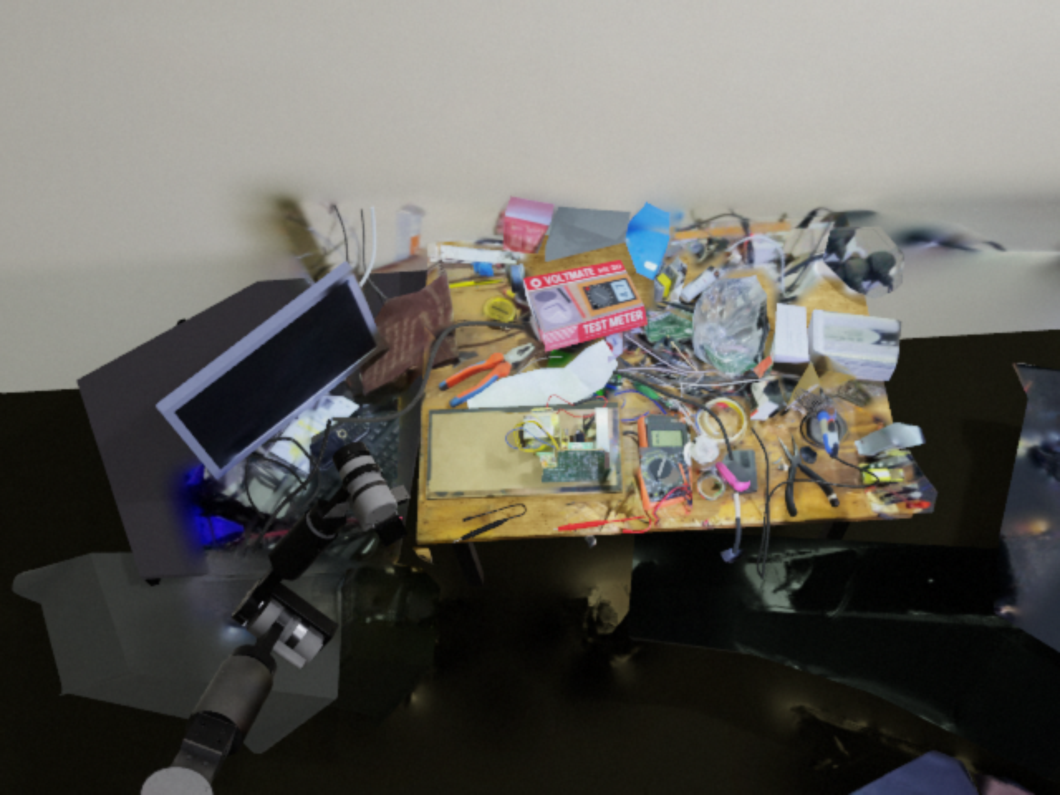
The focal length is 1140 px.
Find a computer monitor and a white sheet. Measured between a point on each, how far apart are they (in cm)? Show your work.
Computer monitor: at (327, 333), depth ≈ 212.2 cm
White sheet: at (577, 386), depth ≈ 218.1 cm
Difference in the image plane ≈ 47.8 cm
Depth difference = 218.1 − 212.2 = 5.9 cm
Distance = √(difference in the image plane² + depth difference²) = √(47.8² + 5.9²) = 48.2 cm
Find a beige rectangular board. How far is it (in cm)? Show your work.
Location: (575, 443)
Edges: (427, 449), (620, 442)
Size in pixels = √((620 − 427)² + (449 − 442)²) = 193 px
Physical size ≈ 36.1 cm
Depth = focal length × physical size ÷ size in pixels = 1140 × 36.1 ÷ 193 = 213.2 cm
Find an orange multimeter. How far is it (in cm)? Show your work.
Location: (656, 433)
Edges: (663, 415), (666, 518)
Size in pixels = √((666 − 663)² + (518 − 415)²) = 103 px
Physical size ≈ 19.6 cm
Depth = focal length × physical size ÷ size in pixels = 1140 × 19.6 ÷ 103 = 216.9 cm
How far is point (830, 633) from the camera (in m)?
2.204
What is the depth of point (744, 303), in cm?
218.3
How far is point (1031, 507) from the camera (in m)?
2.233
